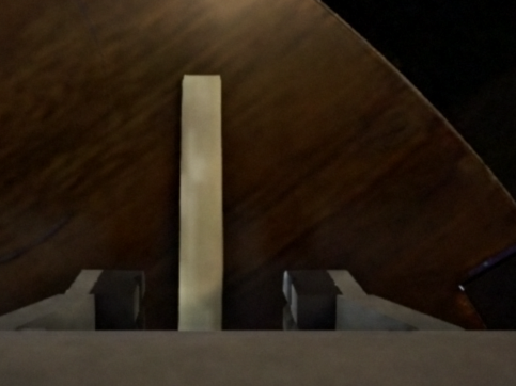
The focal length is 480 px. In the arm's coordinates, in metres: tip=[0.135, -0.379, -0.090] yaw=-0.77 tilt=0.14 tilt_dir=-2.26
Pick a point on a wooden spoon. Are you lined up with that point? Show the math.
Wooden spoon: pixel (193, 173)
Going straight down, the gripper lands at: (213, 281)
Gap right in the image ≈ -0.005 m
Gap up in the image ≈ 0.030 m
Image right, in the arm's axes = (cos(yaw), sin(yaw)) = (cos(-0.77), sin(-0.77)) = (0.718, -0.696)
Image up, in the arm's axes = (-sin(yaw), cos(yaw)) = (0.696, 0.718)
Move = gap right × image right + gap up × image up = -0.005 × (0.718, -0.696) + 0.030 × (0.696, 0.718) = (0.017, 0.025) m
New position = tip + move = (0.135, -0.379) + (0.017, 0.025) = (0.152, -0.354) m
Distance to move = √(0.017² + 0.025²) = 0.030 m
Lined up (within 0.02 m)? 0.030 ≥ 0.02, so no
